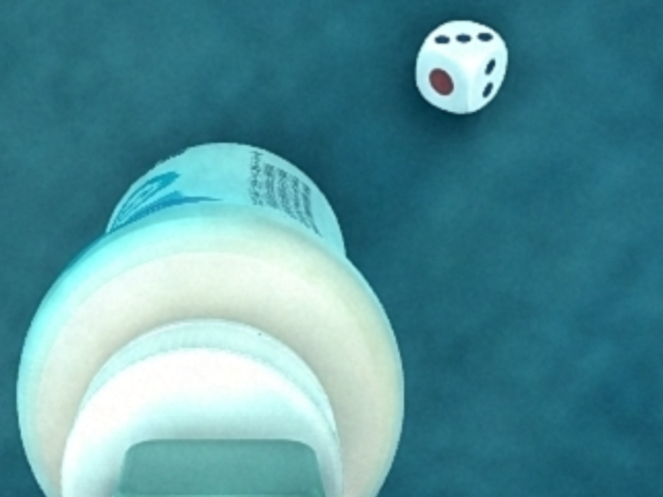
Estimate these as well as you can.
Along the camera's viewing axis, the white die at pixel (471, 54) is 29.4 cm out.
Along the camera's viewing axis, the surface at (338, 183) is 32.2 cm out.
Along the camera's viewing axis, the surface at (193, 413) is 15.6 cm out.
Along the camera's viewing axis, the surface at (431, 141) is 32.2 cm out.
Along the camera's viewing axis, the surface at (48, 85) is 31.1 cm out.
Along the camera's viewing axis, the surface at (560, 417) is 33.9 cm out.
